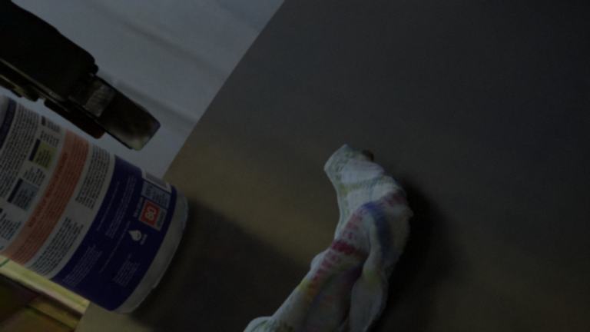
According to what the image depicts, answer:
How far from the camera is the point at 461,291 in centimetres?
104.3

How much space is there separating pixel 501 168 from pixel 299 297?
0.138 meters

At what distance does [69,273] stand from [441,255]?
0.514m

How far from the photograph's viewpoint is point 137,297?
1.547 metres

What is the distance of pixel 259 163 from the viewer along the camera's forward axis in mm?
1470

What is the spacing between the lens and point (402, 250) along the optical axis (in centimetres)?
111.7

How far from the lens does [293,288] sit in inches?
50.09

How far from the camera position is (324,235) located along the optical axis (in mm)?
1270

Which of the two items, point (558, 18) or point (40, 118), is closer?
point (558, 18)

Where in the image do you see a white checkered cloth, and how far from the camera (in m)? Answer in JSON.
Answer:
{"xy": [336, 283], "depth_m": 1.128}

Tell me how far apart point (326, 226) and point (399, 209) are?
0.508 ft

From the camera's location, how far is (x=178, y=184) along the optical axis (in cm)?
164.1

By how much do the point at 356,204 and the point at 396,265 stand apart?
7.2cm

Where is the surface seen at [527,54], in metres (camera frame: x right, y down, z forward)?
(0.126, -0.060, 1.119)

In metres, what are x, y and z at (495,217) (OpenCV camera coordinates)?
(0.103, 0.026, 1.049)

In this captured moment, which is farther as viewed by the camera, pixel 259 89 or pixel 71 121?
pixel 259 89

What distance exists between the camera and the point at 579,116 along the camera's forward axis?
101.9 centimetres

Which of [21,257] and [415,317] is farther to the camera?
[21,257]
